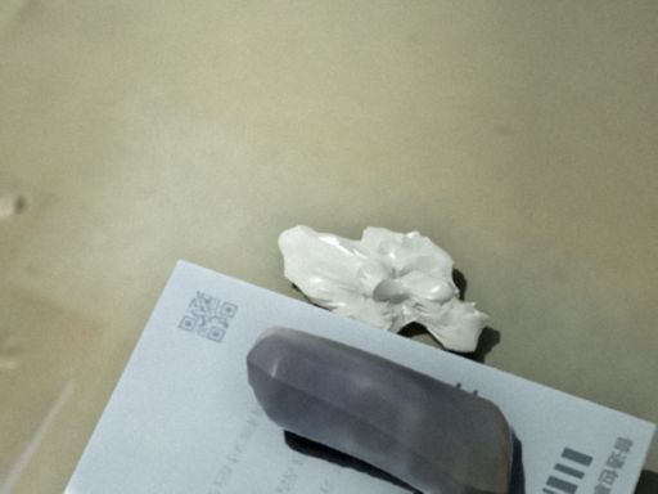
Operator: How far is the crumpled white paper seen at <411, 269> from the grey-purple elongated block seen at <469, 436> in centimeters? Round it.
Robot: 7
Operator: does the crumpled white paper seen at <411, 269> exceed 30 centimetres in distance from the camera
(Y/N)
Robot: Y.
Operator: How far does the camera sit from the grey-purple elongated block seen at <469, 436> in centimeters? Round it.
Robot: 57
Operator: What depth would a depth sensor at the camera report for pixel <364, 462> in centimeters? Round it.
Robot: 58
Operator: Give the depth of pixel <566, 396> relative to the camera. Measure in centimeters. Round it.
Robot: 59
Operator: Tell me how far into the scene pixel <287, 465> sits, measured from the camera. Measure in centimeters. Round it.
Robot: 58
